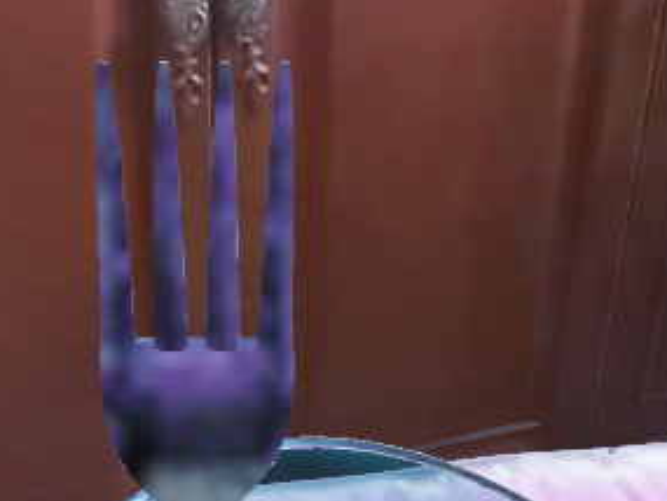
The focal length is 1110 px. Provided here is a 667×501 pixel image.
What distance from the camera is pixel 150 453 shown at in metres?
0.151

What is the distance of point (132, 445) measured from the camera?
5.90 inches

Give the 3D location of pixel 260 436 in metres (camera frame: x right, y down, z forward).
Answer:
(-0.010, 0.026, 0.151)

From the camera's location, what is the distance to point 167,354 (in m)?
0.146

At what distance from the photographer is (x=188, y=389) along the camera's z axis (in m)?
0.149

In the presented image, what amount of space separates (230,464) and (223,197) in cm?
4.0

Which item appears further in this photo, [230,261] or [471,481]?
[471,481]

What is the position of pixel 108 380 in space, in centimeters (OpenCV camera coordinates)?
(-3.0, 1.7, 14.6)

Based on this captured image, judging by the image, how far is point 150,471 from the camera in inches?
5.95

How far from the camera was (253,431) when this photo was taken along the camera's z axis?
0.496 feet

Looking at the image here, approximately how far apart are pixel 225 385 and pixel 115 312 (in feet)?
0.061

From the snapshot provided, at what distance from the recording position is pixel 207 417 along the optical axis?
15.0 centimetres

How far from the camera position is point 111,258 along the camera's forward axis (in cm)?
13.7

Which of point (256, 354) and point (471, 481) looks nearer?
point (256, 354)

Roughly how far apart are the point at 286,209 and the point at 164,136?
0.058ft

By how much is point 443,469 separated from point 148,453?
0.316 feet

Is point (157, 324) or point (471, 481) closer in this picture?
point (157, 324)
